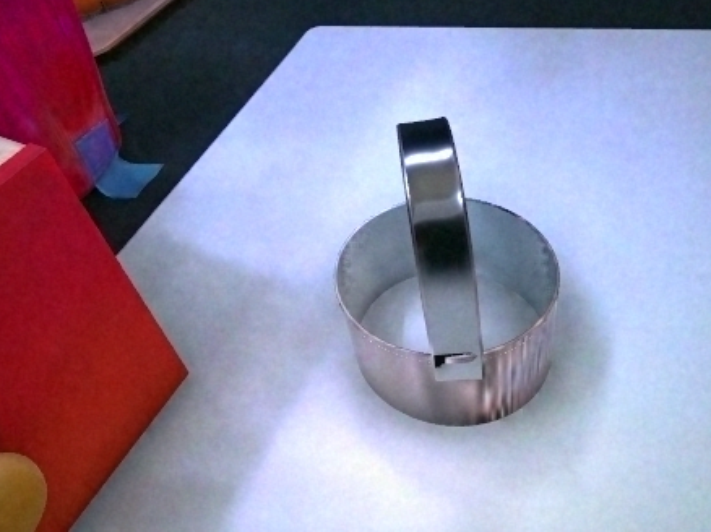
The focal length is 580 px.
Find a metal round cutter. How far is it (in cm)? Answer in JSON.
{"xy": [456, 375], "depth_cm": 13.8}
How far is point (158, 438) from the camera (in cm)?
17.0
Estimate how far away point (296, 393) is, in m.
0.172
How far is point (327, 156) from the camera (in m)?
0.254
